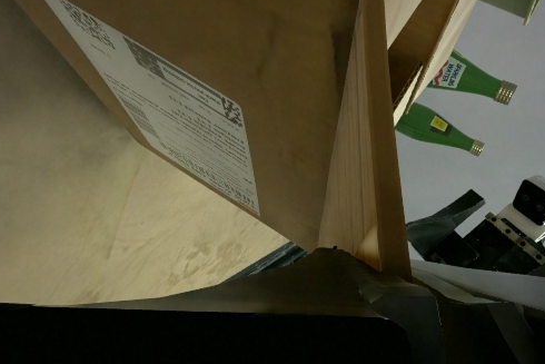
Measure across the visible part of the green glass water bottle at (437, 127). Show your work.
True size ~ 5.4 cm
Endpoints: (429, 143), (443, 117)
Size in pixels = sqrt((443 - 429)**2 + (143 - 117)**2) = 30 px
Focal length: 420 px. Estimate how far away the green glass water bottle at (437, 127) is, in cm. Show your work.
Distance from the camera = focal length * true size / size in pixels = 420 * 5.4 / 30 = 75.6 cm
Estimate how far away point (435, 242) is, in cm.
48.9
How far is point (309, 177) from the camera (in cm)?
12.7
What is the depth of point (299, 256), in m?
0.774
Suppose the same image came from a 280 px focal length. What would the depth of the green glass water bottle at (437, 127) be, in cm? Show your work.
Distance from the camera = focal length * true size / size in pixels = 280 * 5.4 / 30 = 50.4 cm
